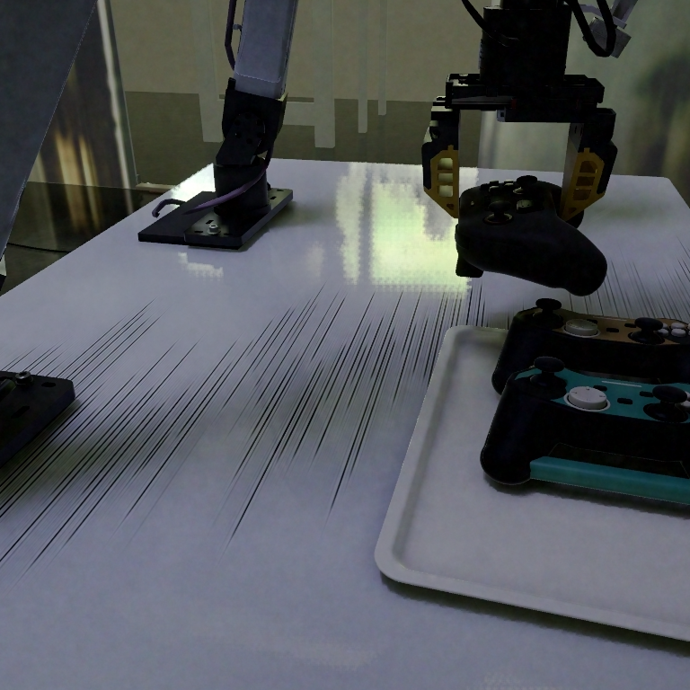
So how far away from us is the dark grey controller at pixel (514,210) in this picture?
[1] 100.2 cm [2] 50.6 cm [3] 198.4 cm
[2] 50.6 cm

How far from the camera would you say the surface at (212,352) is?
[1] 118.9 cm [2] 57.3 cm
[2] 57.3 cm

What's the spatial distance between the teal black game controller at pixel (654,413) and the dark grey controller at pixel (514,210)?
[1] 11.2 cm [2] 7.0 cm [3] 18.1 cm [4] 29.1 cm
[3] 18.1 cm

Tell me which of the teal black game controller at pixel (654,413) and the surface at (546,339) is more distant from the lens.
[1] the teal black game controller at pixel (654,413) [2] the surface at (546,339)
[2] the surface at (546,339)

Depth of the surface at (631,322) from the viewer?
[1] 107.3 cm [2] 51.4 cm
[2] 51.4 cm

